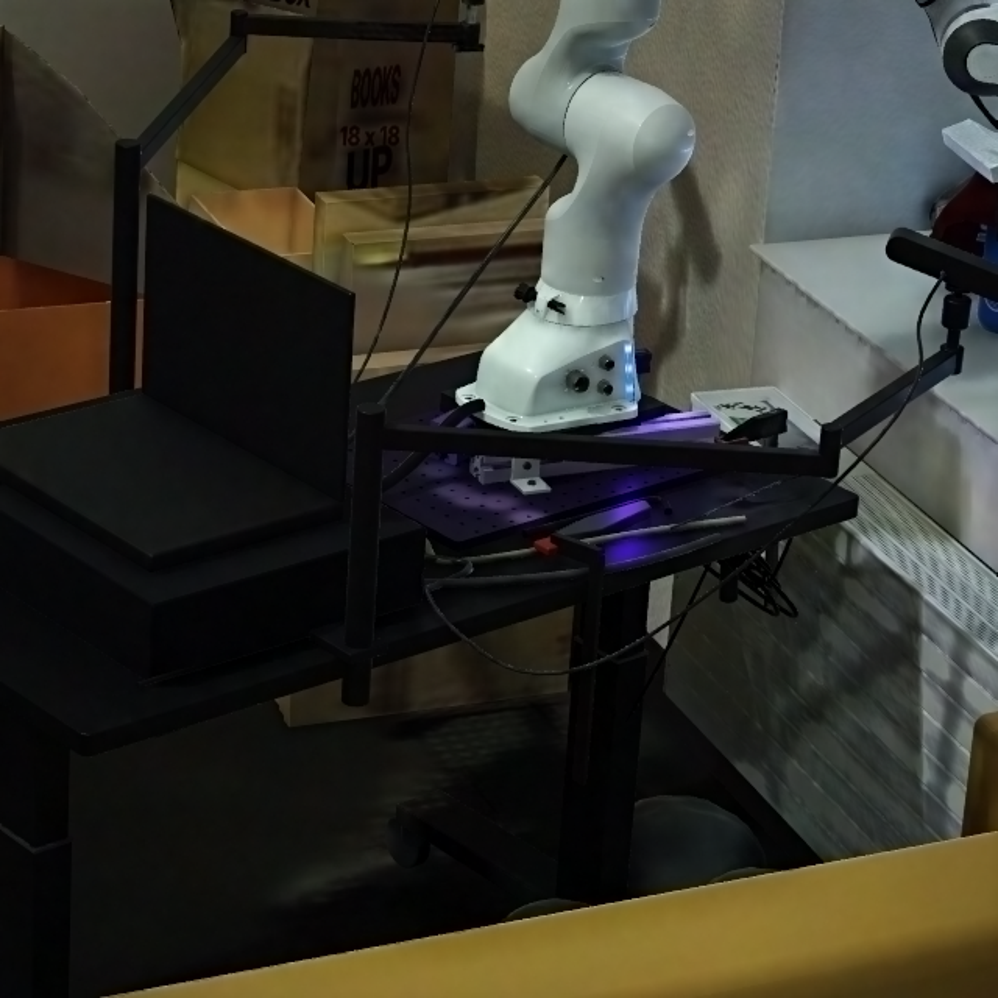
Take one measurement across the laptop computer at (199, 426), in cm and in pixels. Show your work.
Real span ≈ 36.0 cm
Opposite edges: (122, 554), (298, 265)
Apparent span = √((298 − 122)² + (554 − 265)²) = 338 px
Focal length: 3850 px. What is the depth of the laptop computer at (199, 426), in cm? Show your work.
Depth = focal length × real span ÷ apparent span = 3850 × 36.0 ÷ 338 = 410.1 cm
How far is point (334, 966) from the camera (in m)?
2.987
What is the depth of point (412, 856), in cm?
505.4
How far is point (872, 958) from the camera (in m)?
3.064
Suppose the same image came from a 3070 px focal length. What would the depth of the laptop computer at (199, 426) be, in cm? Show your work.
Depth = focal length × real span ÷ apparent span = 3070 × 36.0 ÷ 338 = 327.0 cm
